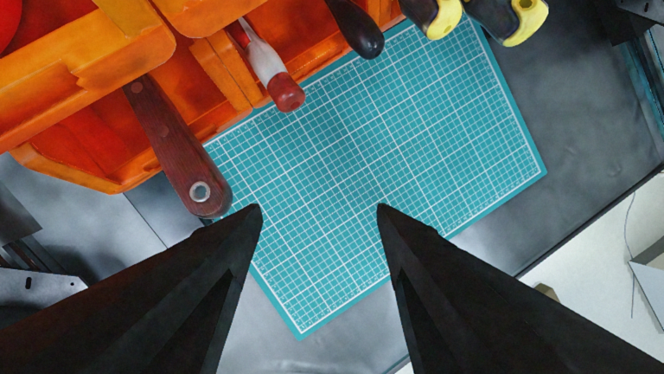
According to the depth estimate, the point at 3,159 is 28 cm from the camera.
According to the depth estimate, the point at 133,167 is 16 cm from the camera.
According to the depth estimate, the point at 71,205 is 29 cm from the camera.
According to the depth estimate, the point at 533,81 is 37 cm from the camera.
